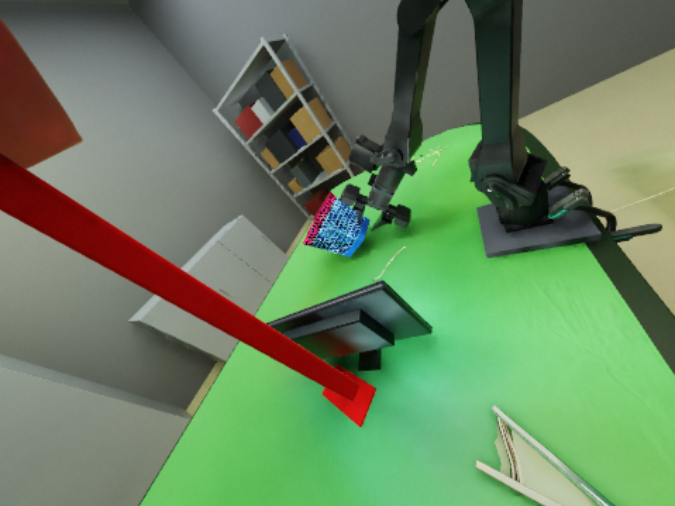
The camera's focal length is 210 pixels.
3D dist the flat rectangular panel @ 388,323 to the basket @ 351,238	30.4cm.
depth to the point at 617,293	24.0cm.
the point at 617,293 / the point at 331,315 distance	36.1cm.
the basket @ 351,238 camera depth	58.0cm.
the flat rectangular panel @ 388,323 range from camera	31.7cm.
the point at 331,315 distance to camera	31.9cm.
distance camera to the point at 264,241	238.8cm.
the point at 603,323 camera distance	23.3cm.
